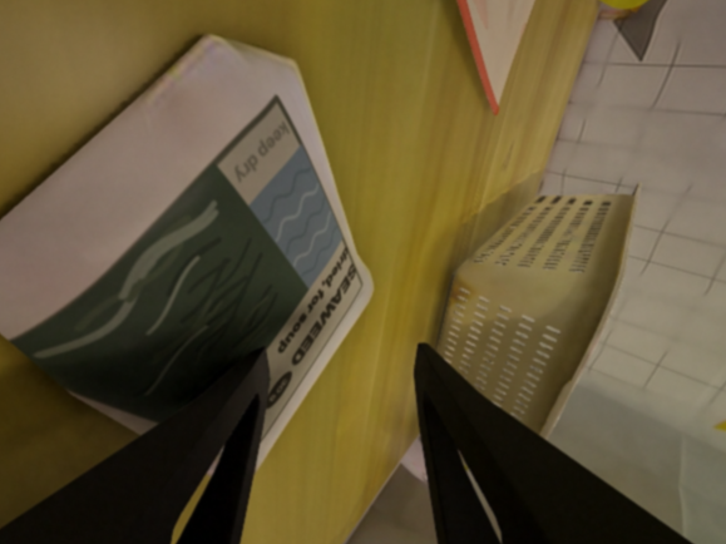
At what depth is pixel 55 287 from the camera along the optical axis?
6.1 centimetres

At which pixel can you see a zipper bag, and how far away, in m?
[497, 28], 0.192 m

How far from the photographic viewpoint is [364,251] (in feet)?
0.541

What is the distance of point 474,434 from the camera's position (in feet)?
0.215

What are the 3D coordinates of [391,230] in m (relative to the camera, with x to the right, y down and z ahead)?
(0.015, -0.022, 0.180)

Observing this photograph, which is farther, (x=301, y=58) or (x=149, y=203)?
(x=301, y=58)

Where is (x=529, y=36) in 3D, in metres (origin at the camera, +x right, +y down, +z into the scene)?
(0.117, -0.166, 0.253)

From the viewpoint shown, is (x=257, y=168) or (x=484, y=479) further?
(x=257, y=168)

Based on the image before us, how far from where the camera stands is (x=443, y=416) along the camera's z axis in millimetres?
84

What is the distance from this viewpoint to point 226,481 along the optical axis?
90 millimetres

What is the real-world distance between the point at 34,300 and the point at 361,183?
11.0cm

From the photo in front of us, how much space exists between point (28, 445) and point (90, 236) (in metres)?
0.052

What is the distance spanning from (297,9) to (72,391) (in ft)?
0.353

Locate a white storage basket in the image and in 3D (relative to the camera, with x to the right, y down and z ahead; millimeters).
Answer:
[493, 277], at (97, 4, 264)

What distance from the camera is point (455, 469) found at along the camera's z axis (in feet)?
0.301

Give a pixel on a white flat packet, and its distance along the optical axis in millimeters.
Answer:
[121,324], 70 millimeters

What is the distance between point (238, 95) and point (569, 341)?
9.41 inches

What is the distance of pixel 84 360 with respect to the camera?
0.070 metres

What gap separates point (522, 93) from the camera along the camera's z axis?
0.285 meters

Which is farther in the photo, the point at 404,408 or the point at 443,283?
the point at 404,408
